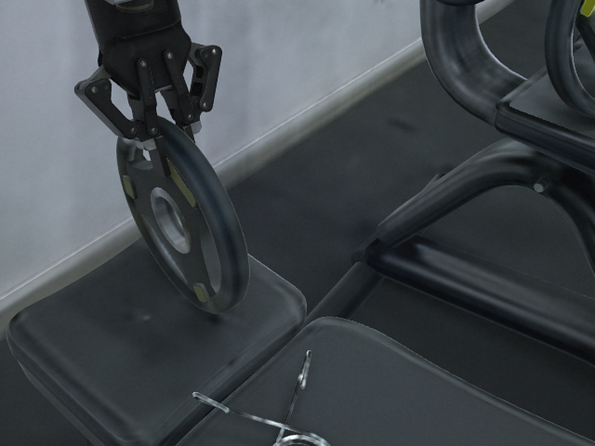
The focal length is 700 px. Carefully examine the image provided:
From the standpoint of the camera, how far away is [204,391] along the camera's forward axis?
67.9 centimetres

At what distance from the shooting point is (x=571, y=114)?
961mm

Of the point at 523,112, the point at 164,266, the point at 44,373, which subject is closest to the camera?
the point at 44,373

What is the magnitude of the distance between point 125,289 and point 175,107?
0.24m

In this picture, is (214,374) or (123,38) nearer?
(123,38)

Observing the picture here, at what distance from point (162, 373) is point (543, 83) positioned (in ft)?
2.27

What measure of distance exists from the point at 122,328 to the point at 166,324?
0.149 ft

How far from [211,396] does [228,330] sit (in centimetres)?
7.1

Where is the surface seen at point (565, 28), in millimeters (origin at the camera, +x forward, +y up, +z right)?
(838, 232, 319)

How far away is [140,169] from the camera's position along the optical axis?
70.2cm

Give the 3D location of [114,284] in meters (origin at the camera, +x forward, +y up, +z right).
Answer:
(0.773, -0.068, -0.200)

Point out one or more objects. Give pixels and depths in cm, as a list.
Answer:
- weight plate (188,250): 68.9 cm
- silver spring barbell clip (305,369): 63.9 cm

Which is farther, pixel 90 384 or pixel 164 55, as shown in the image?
pixel 90 384

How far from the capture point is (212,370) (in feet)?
2.26

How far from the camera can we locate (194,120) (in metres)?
0.63

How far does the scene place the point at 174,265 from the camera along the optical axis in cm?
76.4

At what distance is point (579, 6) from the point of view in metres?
0.84

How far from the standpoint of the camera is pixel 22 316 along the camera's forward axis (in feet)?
2.40
